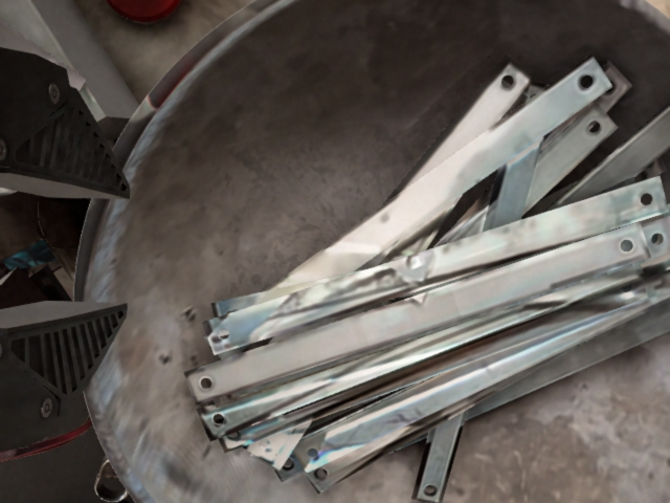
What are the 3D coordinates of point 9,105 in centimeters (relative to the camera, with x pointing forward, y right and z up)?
(13.5, -7.1, 3.2)

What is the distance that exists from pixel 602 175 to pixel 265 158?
17.2 cm

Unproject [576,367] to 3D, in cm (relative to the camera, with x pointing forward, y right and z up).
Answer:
(33.8, 13.2, -6.3)

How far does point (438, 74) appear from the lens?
327 mm

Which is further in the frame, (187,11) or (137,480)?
(187,11)

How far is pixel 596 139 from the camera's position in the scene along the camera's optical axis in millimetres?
312

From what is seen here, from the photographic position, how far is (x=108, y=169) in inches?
7.23

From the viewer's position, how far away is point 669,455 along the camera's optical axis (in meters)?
0.343

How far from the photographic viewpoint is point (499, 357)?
13.00 inches

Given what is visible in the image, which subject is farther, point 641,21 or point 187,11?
point 187,11

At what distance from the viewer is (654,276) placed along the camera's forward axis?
0.319 m

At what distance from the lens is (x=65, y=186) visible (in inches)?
6.54

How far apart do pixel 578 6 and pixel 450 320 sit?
15.7 centimetres

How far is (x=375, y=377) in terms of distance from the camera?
0.326 m

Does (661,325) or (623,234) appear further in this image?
(661,325)

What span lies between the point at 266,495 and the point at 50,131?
0.852 ft

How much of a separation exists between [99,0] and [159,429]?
0.227 m

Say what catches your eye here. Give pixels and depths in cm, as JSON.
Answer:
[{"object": "loose strip", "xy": [391, 277], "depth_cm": 31.2}, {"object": "silver metal strip", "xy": [665, 223], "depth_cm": 30.1}]
